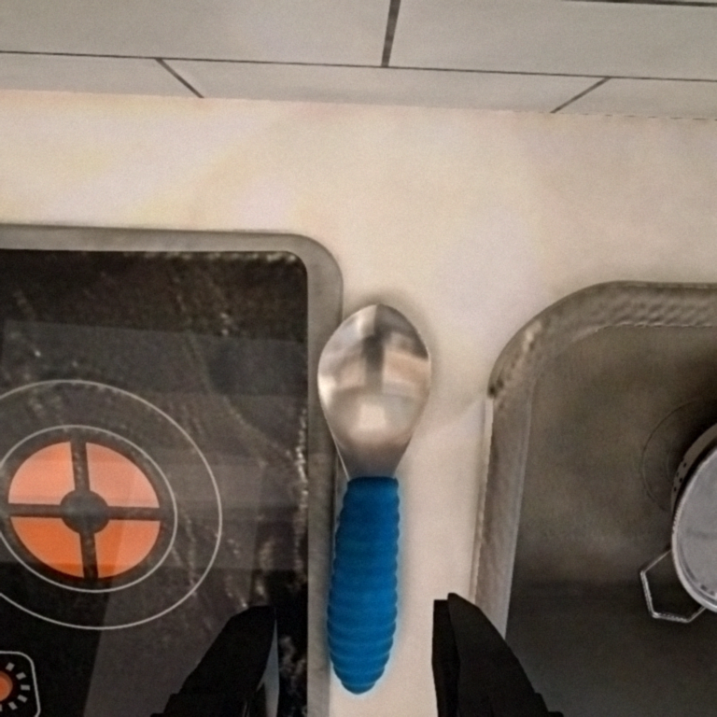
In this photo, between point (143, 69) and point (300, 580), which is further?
point (300, 580)

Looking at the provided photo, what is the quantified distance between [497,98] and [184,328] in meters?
0.109

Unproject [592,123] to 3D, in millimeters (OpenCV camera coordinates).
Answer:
(67, -67, 150)

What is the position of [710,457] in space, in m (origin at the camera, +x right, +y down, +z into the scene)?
(0.137, 0.039, 0.202)

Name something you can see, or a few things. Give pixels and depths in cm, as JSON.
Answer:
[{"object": "spoon", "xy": [389, 390], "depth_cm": 16.7}]

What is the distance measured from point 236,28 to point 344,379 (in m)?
0.097

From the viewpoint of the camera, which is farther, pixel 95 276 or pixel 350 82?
pixel 95 276

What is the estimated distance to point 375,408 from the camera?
0.167 m

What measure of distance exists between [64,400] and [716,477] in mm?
245

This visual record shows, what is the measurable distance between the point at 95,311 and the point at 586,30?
143 mm

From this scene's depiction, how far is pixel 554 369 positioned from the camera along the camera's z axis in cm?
23.6

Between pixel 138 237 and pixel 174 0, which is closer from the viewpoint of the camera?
pixel 174 0

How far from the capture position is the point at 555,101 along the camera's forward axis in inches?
5.38

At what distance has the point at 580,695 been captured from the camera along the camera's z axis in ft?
0.698

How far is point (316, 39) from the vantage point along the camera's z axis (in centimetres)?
9.9

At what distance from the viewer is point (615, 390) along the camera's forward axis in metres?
0.239

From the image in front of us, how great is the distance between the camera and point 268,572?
17.9cm

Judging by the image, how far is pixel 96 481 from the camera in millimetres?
170
